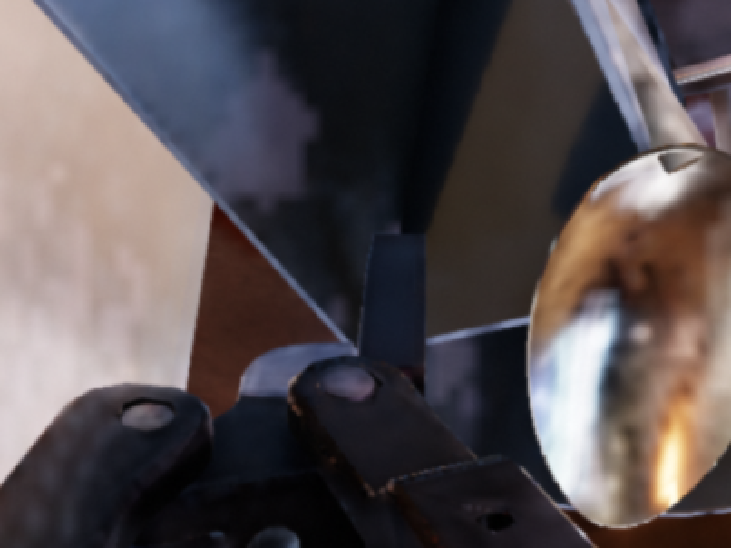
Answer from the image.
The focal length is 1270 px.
Prompt: Could you work out the distance between the spoon seen at (623,429) and the point at (405,449), in inches?
Response: 3.4

Prompt: Tell me how far into the scene the spoon seen at (623,429) sits, measured from the camera. [inches]
Response: 7.5

Prompt: Find the real distance, not the image one, between the point at (142,147) and the point at (385,178). [inches]
Response: 2.7

Prompt: What's the difference between how far the point at (526,124) is and how far the point at (405,449) is from the camera, in inches?
Response: 4.5

Prompt: Give the 3D distance separating the point at (583,499) and the point at (526,124). [inches]
Response: 2.8

Prompt: What depth would a depth sensor at the camera report for the point at (648,227), in inches?
Response: 6.8

Prompt: the depth at the point at (142,147), in inches?
Response: 10.6

Prompt: How far are the point at (648,227) and the point at (113,225) from each other, in inches?
Response: 4.7

